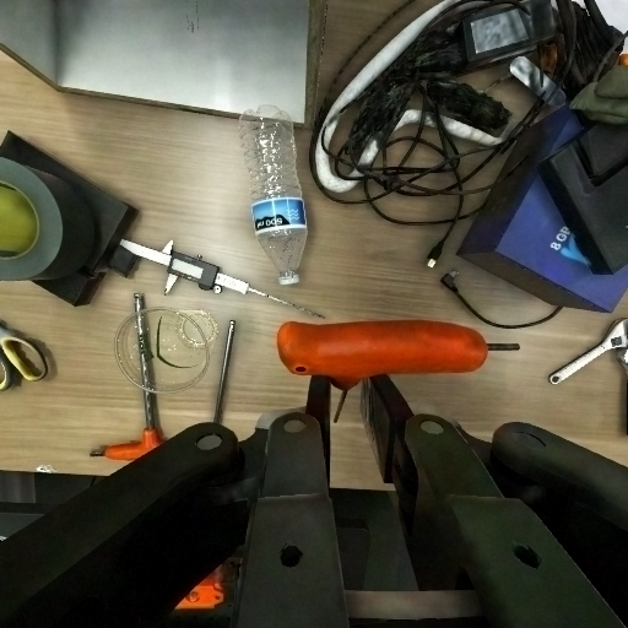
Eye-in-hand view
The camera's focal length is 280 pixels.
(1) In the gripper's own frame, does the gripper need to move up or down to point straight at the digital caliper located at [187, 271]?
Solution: up
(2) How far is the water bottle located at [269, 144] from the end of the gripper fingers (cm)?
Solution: 29.4
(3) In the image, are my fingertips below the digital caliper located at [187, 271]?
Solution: yes
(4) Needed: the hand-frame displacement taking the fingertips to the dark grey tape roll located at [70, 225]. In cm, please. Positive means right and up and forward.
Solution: [-28.1, 7.7, 22.3]
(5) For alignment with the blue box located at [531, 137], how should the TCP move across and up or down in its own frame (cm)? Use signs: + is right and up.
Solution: [25.8, 18.5]
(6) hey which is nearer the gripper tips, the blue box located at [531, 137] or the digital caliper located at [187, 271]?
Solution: digital caliper
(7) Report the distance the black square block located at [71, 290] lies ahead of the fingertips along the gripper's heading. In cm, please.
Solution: 25.3
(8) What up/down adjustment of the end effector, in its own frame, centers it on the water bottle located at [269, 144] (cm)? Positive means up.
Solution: 16.2
